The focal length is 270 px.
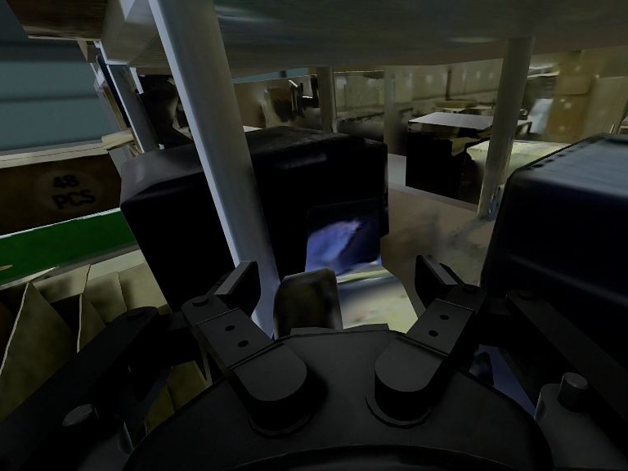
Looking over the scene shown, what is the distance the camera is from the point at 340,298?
173 millimetres

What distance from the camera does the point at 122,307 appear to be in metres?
0.642

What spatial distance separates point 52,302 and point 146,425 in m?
0.280

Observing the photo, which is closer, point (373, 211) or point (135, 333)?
point (135, 333)

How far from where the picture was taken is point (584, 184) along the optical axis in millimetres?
158

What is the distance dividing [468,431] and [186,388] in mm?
744

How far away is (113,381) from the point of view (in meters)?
0.080

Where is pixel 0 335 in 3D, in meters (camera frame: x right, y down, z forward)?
(-0.396, 0.131, 0.428)

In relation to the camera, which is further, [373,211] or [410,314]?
[373,211]

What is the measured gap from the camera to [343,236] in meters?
0.273

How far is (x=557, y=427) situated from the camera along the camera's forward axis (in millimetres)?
52

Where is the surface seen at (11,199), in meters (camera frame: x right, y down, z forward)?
(-0.701, -0.086, 0.780)

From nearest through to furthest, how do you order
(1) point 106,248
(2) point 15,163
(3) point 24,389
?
(3) point 24,389 < (2) point 15,163 < (1) point 106,248

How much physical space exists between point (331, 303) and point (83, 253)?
970 mm

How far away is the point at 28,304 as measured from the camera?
446mm

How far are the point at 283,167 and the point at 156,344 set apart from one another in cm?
22.2

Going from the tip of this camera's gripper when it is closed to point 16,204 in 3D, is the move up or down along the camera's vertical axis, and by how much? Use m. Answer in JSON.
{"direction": "up", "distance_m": 0.093}

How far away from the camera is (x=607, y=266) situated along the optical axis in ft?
0.513

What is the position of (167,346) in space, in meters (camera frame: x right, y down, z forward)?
(-0.047, 0.038, 0.102)

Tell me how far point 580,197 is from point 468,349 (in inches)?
6.50

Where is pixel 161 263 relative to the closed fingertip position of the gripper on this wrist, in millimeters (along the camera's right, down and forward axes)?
(-145, 6, 114)

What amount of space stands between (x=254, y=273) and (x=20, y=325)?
426 millimetres

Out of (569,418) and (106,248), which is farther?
(106,248)

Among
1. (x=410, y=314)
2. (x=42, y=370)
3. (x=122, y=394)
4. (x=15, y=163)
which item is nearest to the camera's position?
(x=122, y=394)

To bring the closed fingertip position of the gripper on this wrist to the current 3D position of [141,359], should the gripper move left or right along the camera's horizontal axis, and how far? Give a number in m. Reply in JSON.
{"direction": "left", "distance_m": 0.071}

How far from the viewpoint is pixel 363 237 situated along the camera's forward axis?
0.888 feet

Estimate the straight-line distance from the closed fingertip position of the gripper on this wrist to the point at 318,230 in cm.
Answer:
13.0
